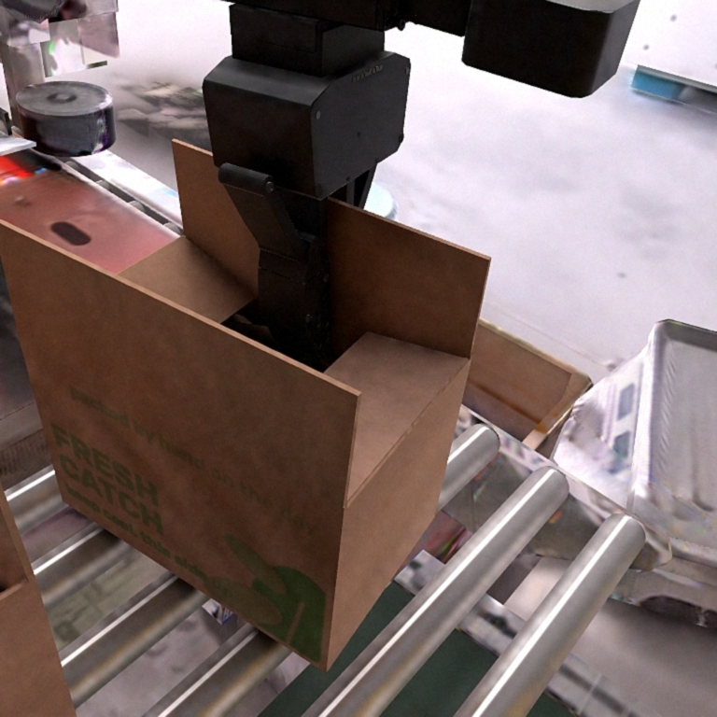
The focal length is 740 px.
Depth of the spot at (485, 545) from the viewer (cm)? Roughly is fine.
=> It's roughly 43 cm from the lens.
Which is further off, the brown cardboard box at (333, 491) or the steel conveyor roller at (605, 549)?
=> The steel conveyor roller sits farther back.
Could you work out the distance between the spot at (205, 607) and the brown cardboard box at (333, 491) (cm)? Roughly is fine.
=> Estimated: 79 cm.
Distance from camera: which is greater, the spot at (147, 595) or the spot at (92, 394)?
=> My answer is the spot at (147, 595).
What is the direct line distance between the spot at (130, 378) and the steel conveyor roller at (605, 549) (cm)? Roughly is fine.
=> They're about 29 cm apart.
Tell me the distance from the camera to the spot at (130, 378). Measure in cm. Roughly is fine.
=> Its depth is about 30 cm.
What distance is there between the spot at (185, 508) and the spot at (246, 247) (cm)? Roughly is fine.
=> 14 cm
